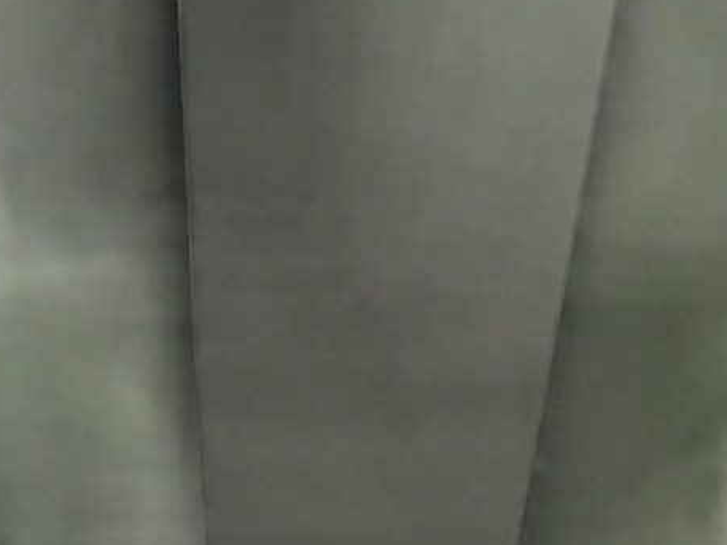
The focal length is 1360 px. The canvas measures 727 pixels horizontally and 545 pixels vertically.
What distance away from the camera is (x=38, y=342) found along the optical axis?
103 mm

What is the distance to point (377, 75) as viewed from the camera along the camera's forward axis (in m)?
0.088

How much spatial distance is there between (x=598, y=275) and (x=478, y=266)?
0.013m

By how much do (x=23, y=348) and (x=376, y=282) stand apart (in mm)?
28

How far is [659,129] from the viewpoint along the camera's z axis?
3.88 inches

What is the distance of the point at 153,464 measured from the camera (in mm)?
109

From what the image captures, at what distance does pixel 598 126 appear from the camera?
98 millimetres

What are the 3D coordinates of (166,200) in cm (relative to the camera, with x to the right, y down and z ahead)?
(-1.4, -0.5, 9.8)

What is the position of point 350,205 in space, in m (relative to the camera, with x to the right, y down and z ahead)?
(-0.001, -0.005, 0.093)

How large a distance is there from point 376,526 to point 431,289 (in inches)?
0.85

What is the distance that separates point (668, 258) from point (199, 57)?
40mm

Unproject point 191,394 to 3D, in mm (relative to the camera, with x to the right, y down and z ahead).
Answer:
(-13, 10, 106)

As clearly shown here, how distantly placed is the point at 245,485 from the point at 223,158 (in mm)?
27

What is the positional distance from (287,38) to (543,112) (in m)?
0.018

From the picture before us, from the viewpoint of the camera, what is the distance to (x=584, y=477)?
113 millimetres

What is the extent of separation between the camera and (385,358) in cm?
9.9

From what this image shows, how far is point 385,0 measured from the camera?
86mm

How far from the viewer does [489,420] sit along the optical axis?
0.103m
